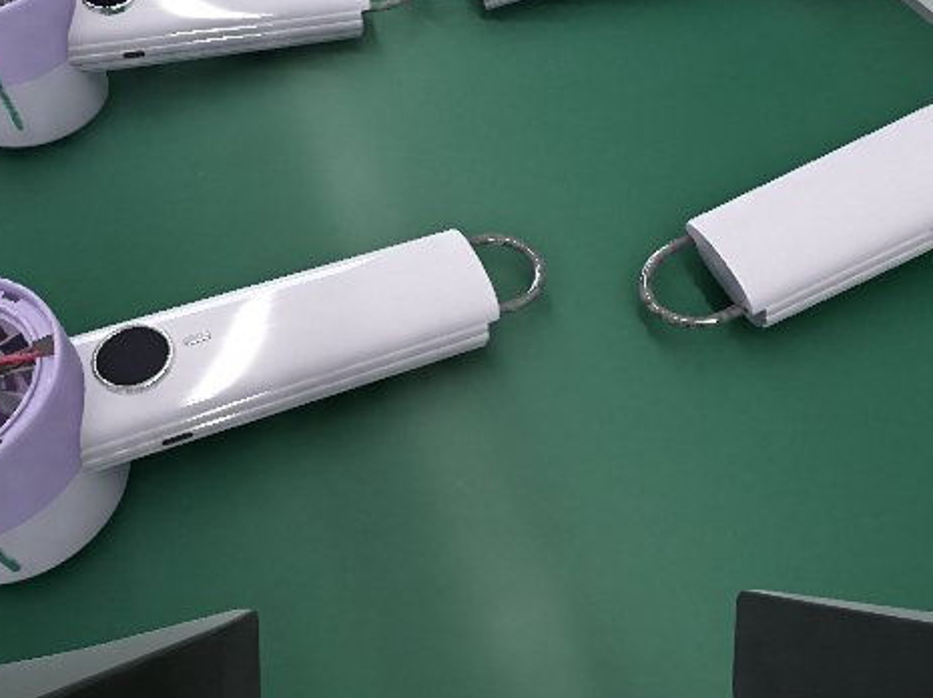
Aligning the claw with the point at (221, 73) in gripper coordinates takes 9.5 cm left and 12.4 cm up.
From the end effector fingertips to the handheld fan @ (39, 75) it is 28.2 cm.
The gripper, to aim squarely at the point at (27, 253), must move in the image up.
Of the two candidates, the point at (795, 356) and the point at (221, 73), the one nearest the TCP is the point at (795, 356).
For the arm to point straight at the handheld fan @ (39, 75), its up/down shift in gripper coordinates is 11.4 cm up.
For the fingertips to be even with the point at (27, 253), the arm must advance 19.6 cm.
